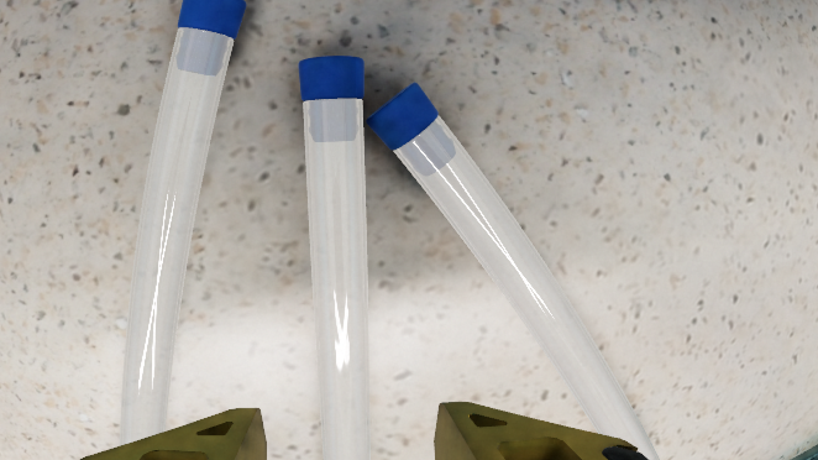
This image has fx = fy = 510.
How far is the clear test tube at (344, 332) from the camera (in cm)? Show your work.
Physical span ≈ 1.4 cm
Endpoints: (315, 334), (367, 332)
Span in the image = √((367 − 315)² + (334 − 332)²) = 52 px
Depth = focal length × physical span ÷ span in the image = 510 × 1.4 ÷ 52 = 13.7 cm
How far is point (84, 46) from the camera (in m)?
0.12
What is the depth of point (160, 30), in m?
0.12
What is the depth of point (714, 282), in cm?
14.2
